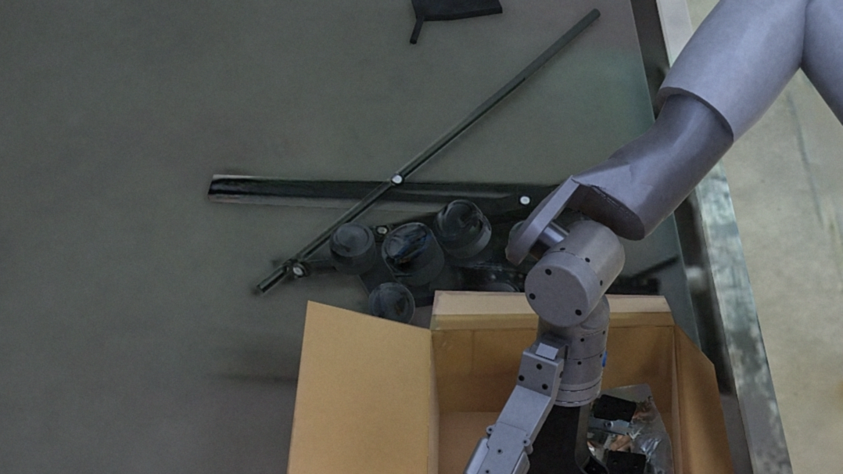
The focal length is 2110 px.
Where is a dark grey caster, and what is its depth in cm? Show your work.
Position in the image: (349, 244)
Opposite edges: (348, 223), (357, 275)
Apparent size = sqrt((357 - 348)^2 + (275 - 223)^2) = 53 px
Actual size: about 5.6 cm
Depth = focal length * actual size / apparent size = 2110 * 5.6 / 53 = 222.9 cm
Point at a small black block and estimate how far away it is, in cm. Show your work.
Position in the image: (615, 407)
Opposite edges: (596, 405), (633, 414)
Apparent size = sqrt((633 - 596)^2 + (414 - 405)^2) = 38 px
Actual size: about 3.7 cm
Depth = focal length * actual size / apparent size = 2110 * 3.7 / 38 = 205.4 cm
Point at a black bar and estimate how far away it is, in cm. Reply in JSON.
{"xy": [512, 199], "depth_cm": 227.9}
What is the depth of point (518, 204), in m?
2.27
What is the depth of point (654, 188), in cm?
167.4
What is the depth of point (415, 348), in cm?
200.2
